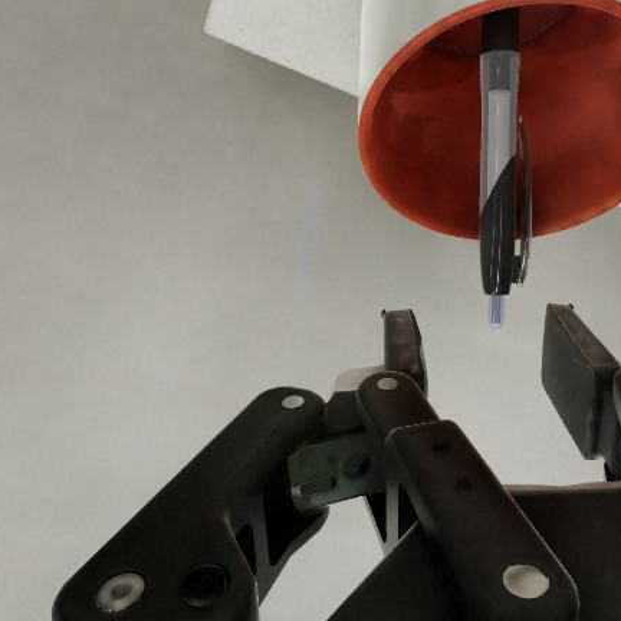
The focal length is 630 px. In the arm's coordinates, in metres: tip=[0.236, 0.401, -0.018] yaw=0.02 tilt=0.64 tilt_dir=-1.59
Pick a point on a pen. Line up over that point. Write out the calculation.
Pen: at (498, 258)
Where the gripper would land: (467, 235)
Offset right in the image ≈ 0.008 m
Offset up in the image ≈ 0.004 m
Image right, in the arm's axes = (cos(yaw), sin(yaw)) = (cos(0.02), sin(0.02)) = (1.000, 0.020)
Image up, in the arm's axes = (-sin(yaw), cos(yaw)) = (-0.020, 1.000)
Move = offset right · image right + offset up · image up = 0.008 · (1.000, 0.020) + 0.004 · (-0.020, 1.000) = (0.008, 0.004) m
Goal = tip + move = (0.236, 0.401) + (0.008, 0.004) = (0.244, 0.405) m
Distance to move = √(0.008² + 0.004²) = 0.009 m
Lined up already (within 0.02 m)? 0.009 < 0.02, so yes
